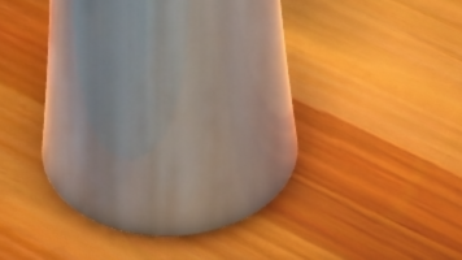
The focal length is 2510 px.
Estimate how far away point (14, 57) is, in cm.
50.4
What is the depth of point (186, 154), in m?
0.45
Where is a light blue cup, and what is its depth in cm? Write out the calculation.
Position in the image: (188, 26)
Edges: (49, 21), (282, 21)
Size in pixels = 282 − 49 = 233 px
Actual size ≈ 4.2 cm
Distance from the camera = focal length × actual size / size in pixels = 2510 × 4.2 / 233 = 45.2 cm
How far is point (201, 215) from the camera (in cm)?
45.8
